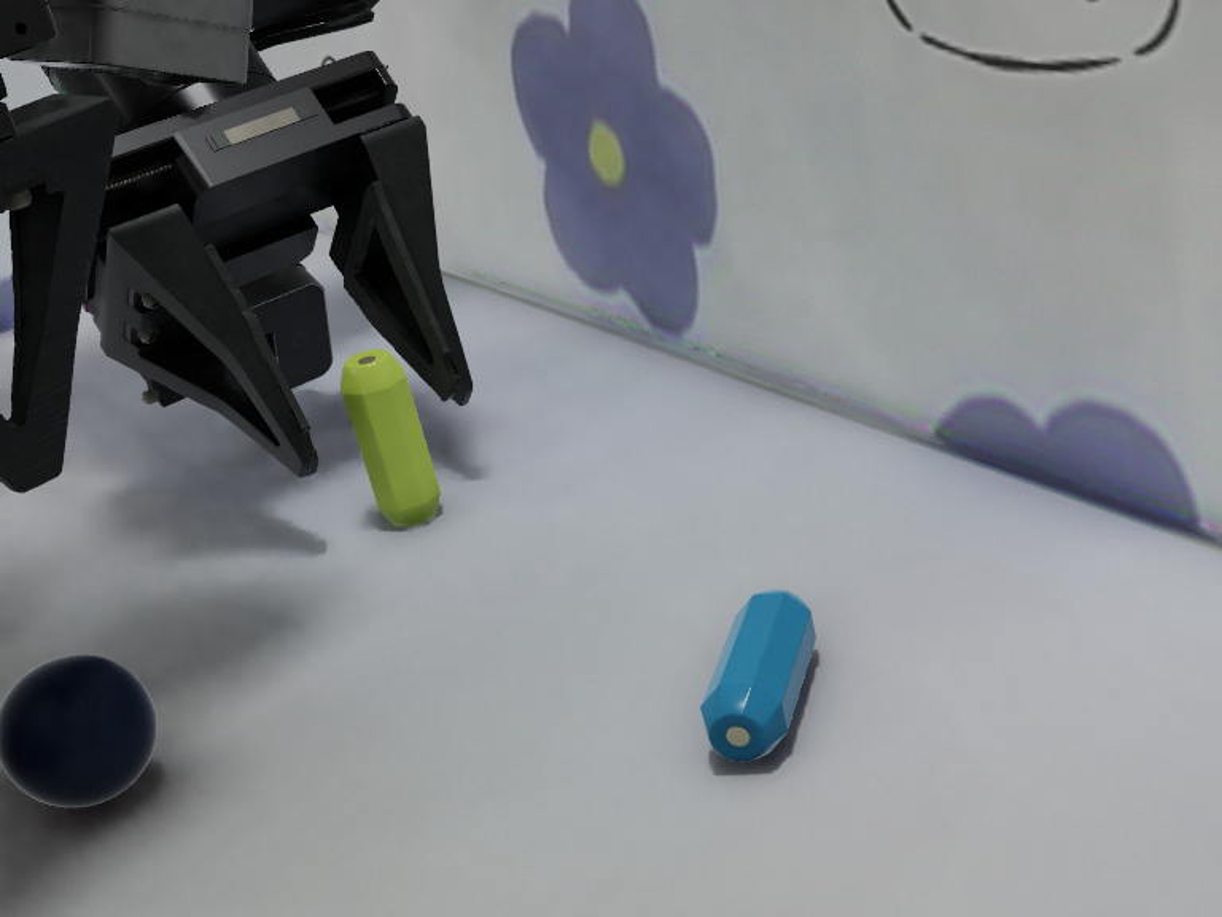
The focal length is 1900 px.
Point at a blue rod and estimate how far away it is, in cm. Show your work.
Location: (778, 650)
Opposite edges: (719, 660), (800, 691)
Span in the image = √((800 − 719)² + (691 − 660)²) = 87 px
Actual span ≈ 2.0 cm
Distance = focal length × actual span / span in the image = 1900 × 2.0 / 87 = 43.7 cm
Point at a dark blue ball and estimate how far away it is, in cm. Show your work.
Location: (94, 710)
Opposite edges: (78, 654), (78, 807)
Span in the image = 807 − 654 = 153 px
Actual span ≈ 3.5 cm
Distance = focal length × actual span / span in the image = 1900 × 3.5 / 153 = 43.5 cm
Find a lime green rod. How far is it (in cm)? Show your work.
Location: (416, 495)
Opposite edges: (364, 352), (416, 525)
Span in the image = √((416 − 364)² + (525 − 352)²) = 181 px
Actual span ≈ 5.3 cm
Distance = focal length × actual span / span in the image = 1900 × 5.3 / 181 = 55.6 cm
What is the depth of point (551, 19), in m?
0.632
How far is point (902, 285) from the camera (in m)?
0.534
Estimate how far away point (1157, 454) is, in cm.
47.7
